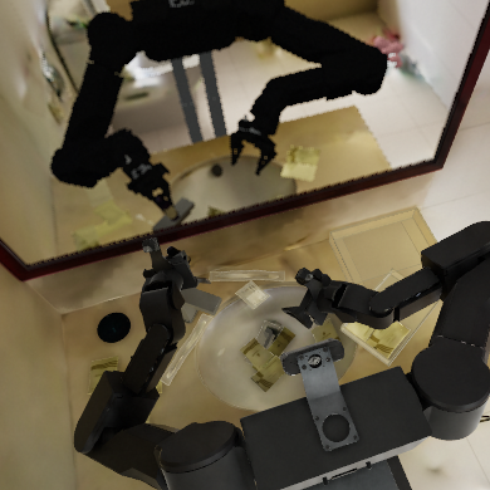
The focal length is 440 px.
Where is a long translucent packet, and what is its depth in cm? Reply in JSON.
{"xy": [199, 331], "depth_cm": 116.0}
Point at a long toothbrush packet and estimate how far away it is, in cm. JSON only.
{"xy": [245, 274], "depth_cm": 123.8}
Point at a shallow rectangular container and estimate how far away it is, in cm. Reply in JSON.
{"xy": [397, 243], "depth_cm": 123.3}
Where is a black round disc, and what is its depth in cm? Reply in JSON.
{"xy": [109, 329], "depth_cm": 117.8}
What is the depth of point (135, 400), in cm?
87.2
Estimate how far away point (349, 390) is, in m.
0.67
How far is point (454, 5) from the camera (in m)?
0.78
